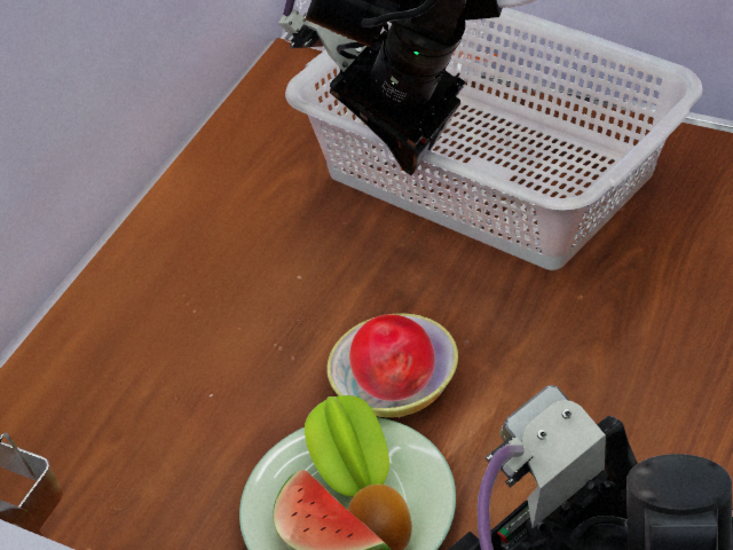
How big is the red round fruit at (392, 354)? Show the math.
Physical span ~ 7.8 cm
Edge pixels: (392, 313), (392, 400)
Span in pixels = 400 - 313 = 87 px
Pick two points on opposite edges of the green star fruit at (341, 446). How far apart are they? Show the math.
Physical span ~ 6.5 cm
Edge pixels: (312, 459), (381, 429)
Span in pixels = sqrt((381 - 312)**2 + (459 - 429)**2) = 75 px
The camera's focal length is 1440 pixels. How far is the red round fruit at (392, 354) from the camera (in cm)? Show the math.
Distance = focal length * physical span / span in pixels = 1440 * 7.8 / 87 = 129.1 cm
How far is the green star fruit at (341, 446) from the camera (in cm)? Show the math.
Distance = focal length * physical span / span in pixels = 1440 * 6.5 / 75 = 124.8 cm
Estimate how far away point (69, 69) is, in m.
1.42
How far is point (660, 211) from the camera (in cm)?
145.9
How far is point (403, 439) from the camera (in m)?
1.27
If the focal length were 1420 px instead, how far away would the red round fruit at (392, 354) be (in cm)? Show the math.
Distance = focal length * physical span / span in pixels = 1420 * 7.8 / 87 = 127.3 cm
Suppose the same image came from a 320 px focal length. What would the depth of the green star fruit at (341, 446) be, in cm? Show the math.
Distance = focal length * physical span / span in pixels = 320 * 6.5 / 75 = 27.7 cm
